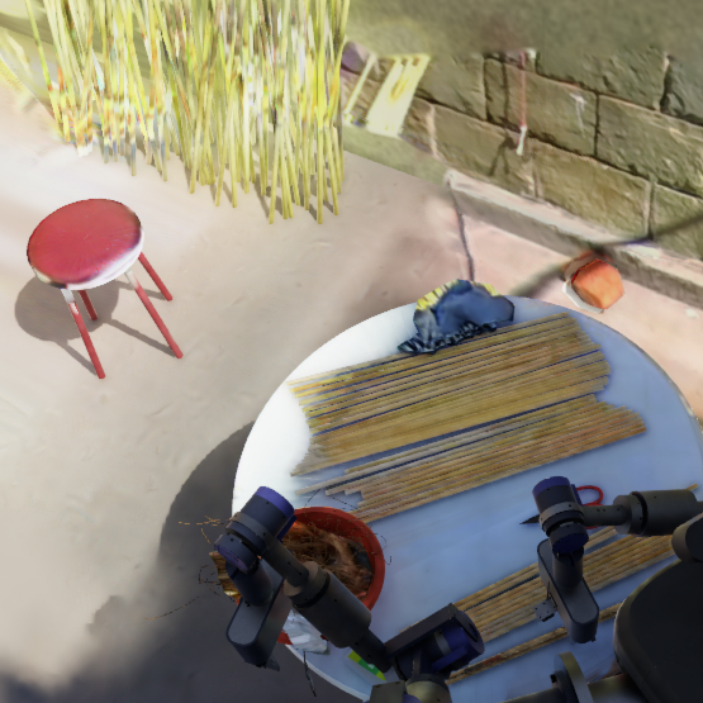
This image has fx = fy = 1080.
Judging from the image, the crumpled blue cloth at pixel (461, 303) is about 0.6 feet long.
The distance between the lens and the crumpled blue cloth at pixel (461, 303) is 7.2 feet.
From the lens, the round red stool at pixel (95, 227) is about 9.3 feet away.
